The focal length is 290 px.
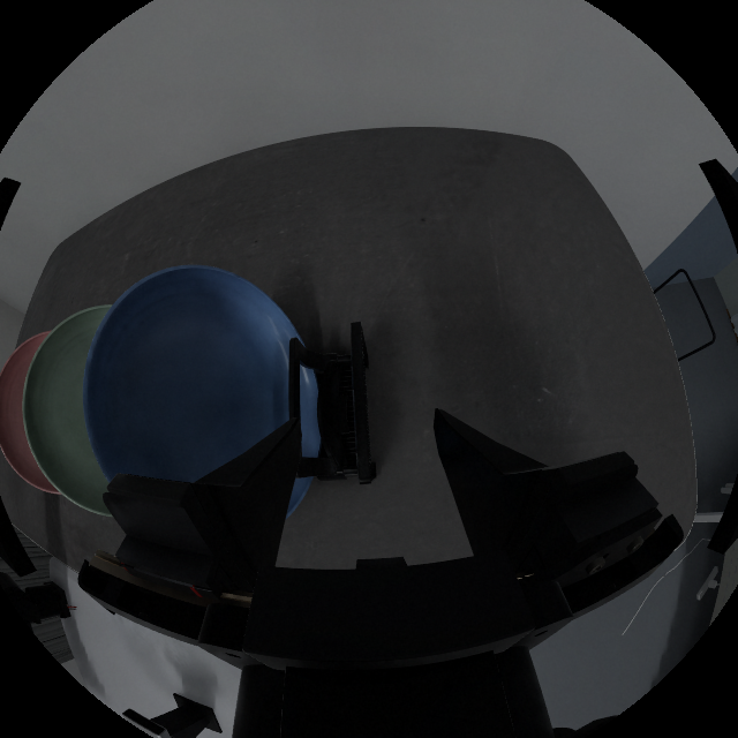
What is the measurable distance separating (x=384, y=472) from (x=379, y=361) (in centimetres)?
10.7

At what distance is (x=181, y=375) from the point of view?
0.576ft

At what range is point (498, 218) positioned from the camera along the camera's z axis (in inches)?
13.47

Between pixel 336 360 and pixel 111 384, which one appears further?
pixel 336 360

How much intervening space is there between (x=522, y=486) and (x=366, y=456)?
0.444 ft

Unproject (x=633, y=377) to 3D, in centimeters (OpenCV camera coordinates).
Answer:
(33.1, 1.1, 26.3)

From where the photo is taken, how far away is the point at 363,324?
30.3 centimetres

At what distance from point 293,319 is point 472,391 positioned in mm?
201

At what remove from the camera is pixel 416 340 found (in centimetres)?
29.4

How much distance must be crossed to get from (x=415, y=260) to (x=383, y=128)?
0.345 m

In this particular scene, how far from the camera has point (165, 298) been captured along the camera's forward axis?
6.61 inches

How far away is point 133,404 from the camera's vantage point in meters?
0.140

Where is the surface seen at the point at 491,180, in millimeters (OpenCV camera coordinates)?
(193, -296, 369)

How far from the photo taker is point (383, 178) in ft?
1.234

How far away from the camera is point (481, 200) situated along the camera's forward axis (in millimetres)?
354

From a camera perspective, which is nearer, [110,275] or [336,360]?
[336,360]

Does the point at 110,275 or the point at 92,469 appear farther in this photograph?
the point at 110,275
